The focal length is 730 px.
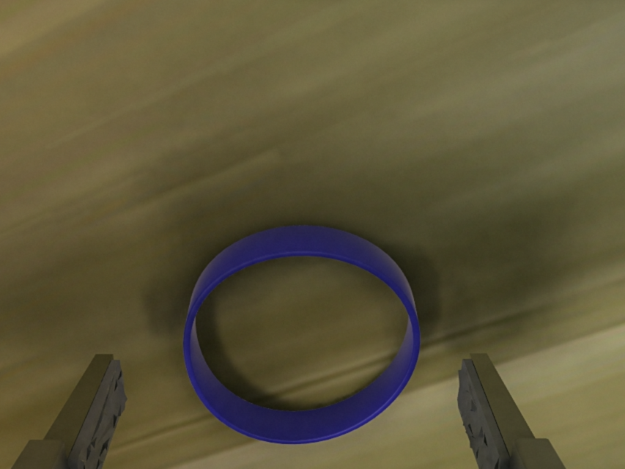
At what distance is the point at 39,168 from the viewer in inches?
6.99

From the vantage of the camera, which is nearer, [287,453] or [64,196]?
[64,196]

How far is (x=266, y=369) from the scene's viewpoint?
0.214 metres

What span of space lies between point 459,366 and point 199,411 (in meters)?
0.079

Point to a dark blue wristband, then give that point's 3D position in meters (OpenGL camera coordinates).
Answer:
[379, 393], at (0.019, -0.045, -0.208)

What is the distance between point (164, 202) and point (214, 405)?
61 millimetres

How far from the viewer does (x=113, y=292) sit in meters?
0.198

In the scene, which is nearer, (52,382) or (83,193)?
(83,193)

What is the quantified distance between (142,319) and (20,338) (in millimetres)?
36

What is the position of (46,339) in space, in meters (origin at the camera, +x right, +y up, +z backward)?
(-0.076, -0.030, -0.207)

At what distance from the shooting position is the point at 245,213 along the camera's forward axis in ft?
0.607

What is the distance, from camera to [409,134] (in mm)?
174

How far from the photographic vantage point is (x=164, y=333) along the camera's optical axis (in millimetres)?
206

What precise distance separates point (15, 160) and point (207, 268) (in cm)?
5.4

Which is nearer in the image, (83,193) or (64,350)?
(83,193)

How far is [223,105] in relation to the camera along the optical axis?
0.555 ft

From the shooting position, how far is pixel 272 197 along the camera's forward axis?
0.599 ft

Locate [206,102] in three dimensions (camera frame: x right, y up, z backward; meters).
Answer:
(-0.024, 0.030, -0.169)
